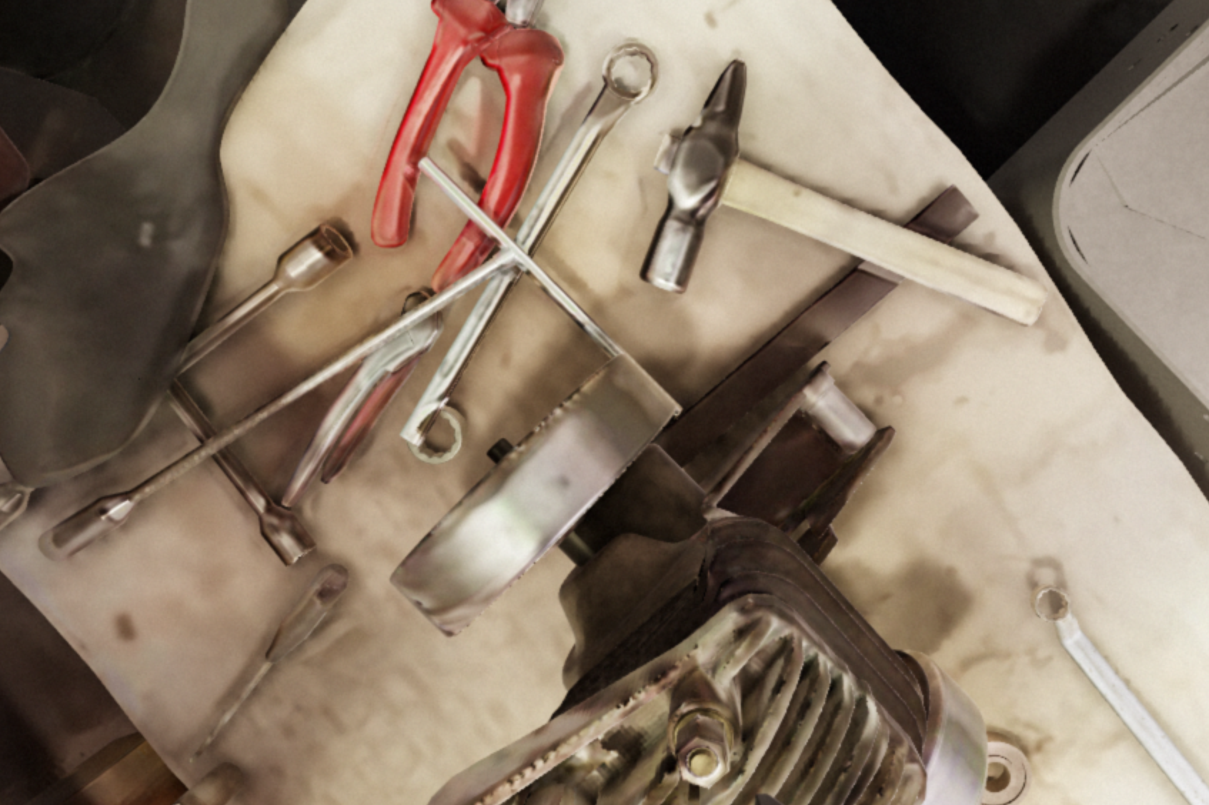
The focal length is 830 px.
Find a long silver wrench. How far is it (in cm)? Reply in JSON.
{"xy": [1186, 780], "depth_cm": 38.7}
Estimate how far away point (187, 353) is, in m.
0.39
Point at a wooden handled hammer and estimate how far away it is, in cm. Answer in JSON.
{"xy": [670, 264], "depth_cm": 36.9}
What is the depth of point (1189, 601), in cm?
39.8
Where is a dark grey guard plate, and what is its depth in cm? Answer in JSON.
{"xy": [119, 276], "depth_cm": 36.5}
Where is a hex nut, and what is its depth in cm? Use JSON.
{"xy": [701, 734], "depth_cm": 17.8}
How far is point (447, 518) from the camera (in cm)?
27.5
